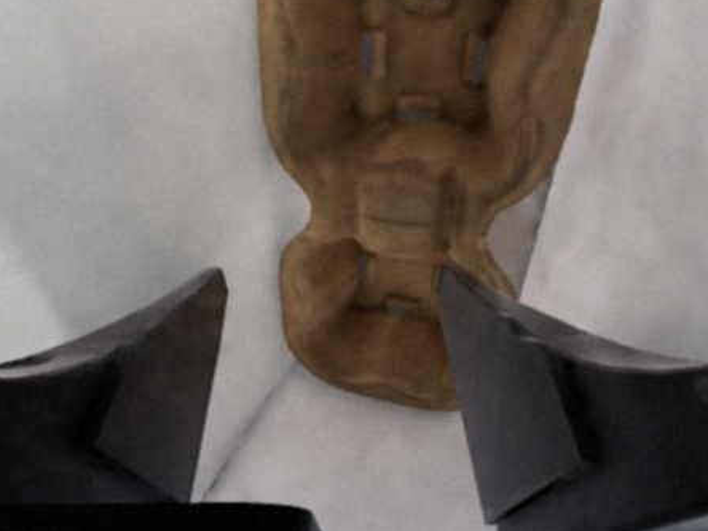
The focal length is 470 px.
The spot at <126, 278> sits 132 mm from the camera.
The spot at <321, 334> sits 248 mm from the camera.
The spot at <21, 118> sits 92 mm from the camera.
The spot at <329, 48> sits 171 mm from the camera.
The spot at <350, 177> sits 192 mm from the camera.
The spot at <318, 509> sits 192 mm from the camera.
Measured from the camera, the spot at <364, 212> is 188 mm away.
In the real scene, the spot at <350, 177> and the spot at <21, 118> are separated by 120 mm, point to point.
